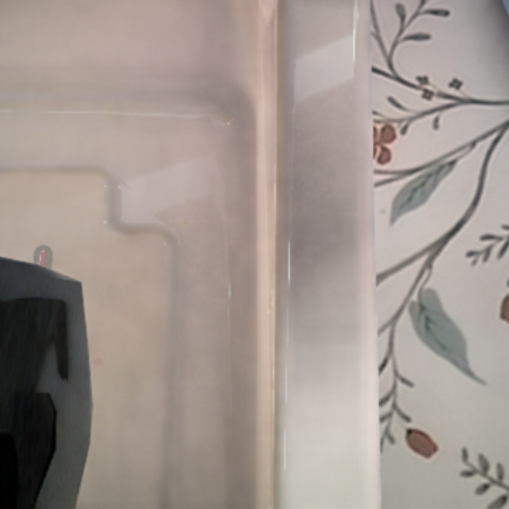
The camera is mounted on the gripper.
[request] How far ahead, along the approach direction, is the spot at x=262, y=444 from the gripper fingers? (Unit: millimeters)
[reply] 148 mm or so.
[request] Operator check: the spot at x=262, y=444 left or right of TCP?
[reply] Should be left.
